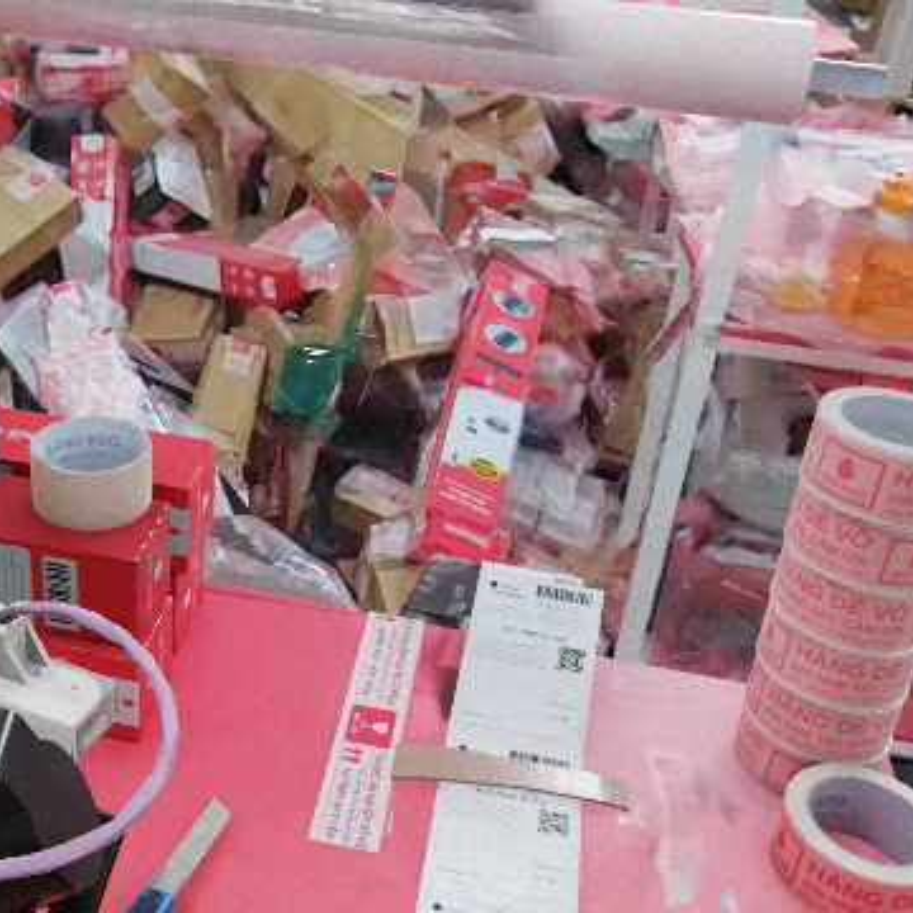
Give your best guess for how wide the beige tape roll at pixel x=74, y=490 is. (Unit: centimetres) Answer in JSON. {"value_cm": 8.4}
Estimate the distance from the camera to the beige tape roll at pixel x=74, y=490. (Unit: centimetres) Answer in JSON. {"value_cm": 82.3}
